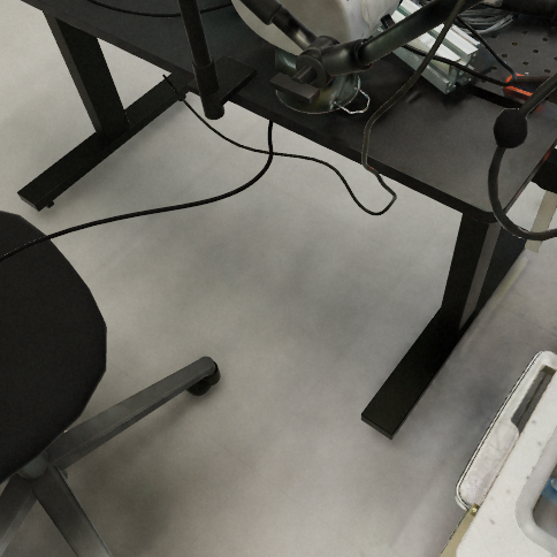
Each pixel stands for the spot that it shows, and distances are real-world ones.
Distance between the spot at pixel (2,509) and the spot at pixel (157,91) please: I get 1139 millimetres.
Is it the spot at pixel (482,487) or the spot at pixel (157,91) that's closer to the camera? The closer one is the spot at pixel (482,487).
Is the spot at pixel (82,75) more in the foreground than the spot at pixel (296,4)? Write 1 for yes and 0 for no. 0
